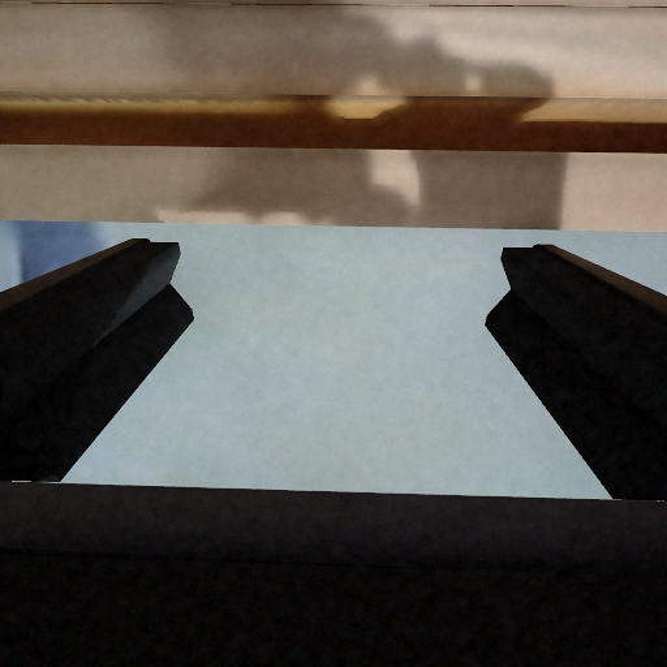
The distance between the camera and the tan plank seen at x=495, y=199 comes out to 8.7 centimetres.
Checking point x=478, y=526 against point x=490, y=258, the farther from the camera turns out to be point x=490, y=258.
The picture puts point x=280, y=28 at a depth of 8.3 centimetres.
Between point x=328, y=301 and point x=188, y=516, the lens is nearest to point x=188, y=516.
